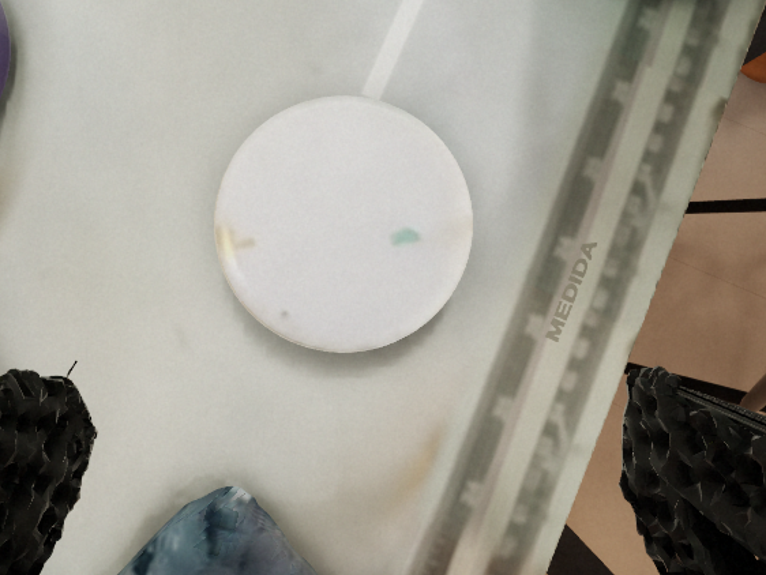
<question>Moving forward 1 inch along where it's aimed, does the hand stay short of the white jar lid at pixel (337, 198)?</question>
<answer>yep</answer>
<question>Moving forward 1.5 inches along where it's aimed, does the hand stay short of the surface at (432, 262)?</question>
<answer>yep</answer>
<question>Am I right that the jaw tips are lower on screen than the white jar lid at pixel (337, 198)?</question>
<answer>yep</answer>
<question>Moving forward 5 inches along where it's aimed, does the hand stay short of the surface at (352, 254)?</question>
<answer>nope</answer>
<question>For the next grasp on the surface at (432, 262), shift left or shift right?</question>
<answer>right</answer>
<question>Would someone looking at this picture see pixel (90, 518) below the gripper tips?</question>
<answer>yep</answer>
